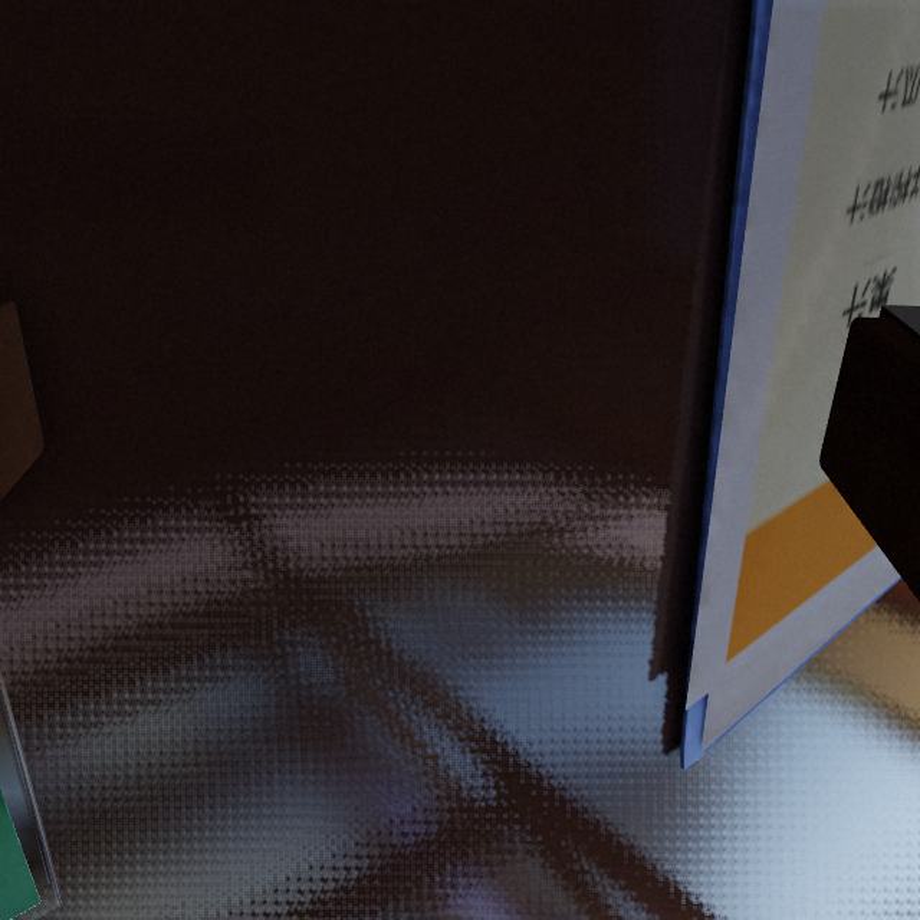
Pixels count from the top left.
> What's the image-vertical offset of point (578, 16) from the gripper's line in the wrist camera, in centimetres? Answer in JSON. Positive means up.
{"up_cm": 2.8}
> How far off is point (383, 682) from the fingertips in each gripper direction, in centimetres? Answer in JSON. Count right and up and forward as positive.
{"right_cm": -1.0, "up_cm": -6.5, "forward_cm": 3.4}
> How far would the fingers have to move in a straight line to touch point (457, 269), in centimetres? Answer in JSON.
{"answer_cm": 4.2}
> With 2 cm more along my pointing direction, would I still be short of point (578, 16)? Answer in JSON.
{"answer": true}
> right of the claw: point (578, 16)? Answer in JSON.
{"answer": true}
